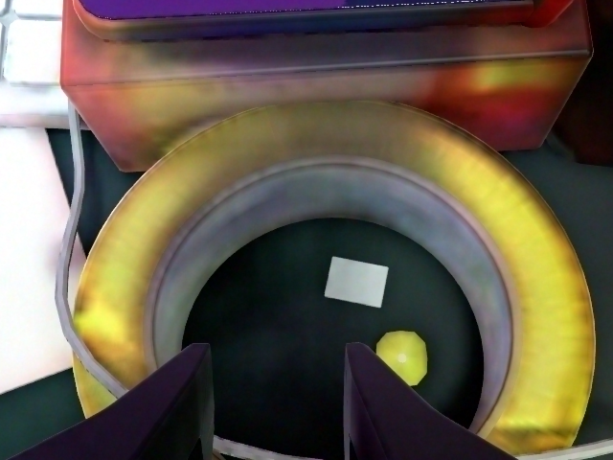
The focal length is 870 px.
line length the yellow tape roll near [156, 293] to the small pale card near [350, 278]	6 centimetres
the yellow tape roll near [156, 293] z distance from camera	19 centimetres
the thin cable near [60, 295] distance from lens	19 centimetres
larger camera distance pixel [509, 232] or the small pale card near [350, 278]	The small pale card near [350, 278]
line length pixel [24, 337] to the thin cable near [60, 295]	5 centimetres
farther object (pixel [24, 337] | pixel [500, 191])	Pixel [24, 337]
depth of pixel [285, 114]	20 centimetres
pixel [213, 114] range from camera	20 centimetres
